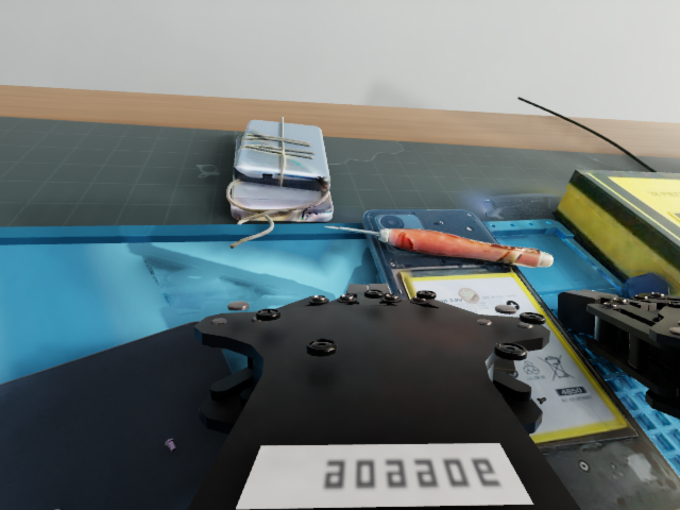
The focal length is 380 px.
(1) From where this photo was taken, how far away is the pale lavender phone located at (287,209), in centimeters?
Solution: approx. 22.2 centimeters
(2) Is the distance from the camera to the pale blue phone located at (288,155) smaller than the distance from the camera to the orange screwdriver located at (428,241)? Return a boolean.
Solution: false
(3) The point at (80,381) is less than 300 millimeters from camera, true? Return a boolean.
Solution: true
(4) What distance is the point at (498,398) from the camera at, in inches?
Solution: approx. 2.4 inches
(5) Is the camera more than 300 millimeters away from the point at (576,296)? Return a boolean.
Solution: false
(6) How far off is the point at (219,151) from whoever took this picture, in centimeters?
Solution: approx. 29.7 centimeters
